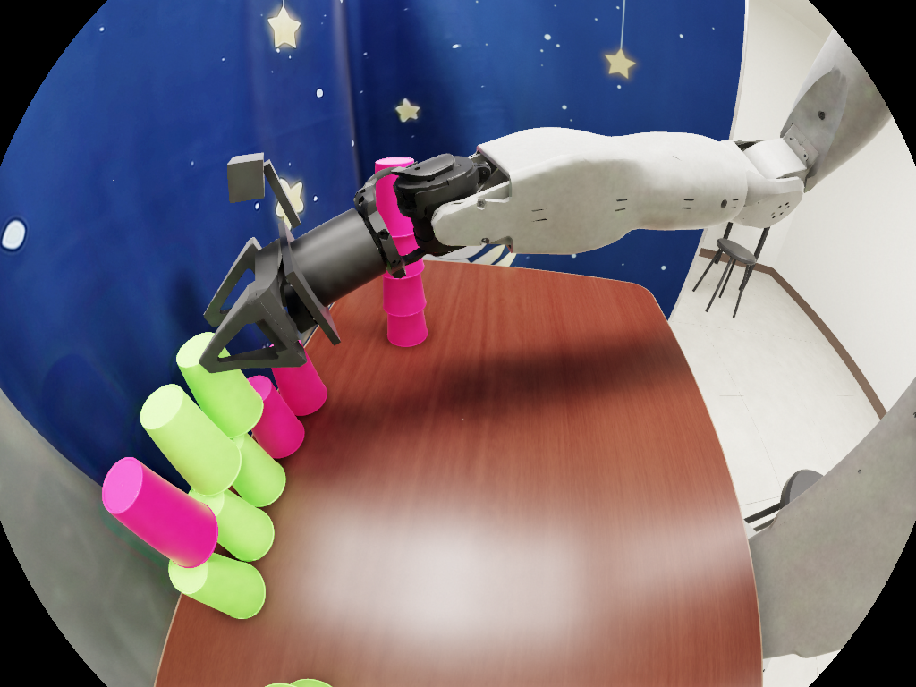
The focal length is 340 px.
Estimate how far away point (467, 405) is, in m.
0.395
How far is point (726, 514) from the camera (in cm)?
26.5
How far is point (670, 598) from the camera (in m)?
0.210
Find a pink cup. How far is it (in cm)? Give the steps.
Position in the image: (417, 334)
Opposite edges: (387, 331), (426, 327)
Span in the image = sqrt((426 - 387)**2 + (331 - 327)**2) = 39 px
Physical span ~ 5.6 cm
Depth = focal length * physical span / span in the image = 340 * 5.6 / 39 = 48.8 cm
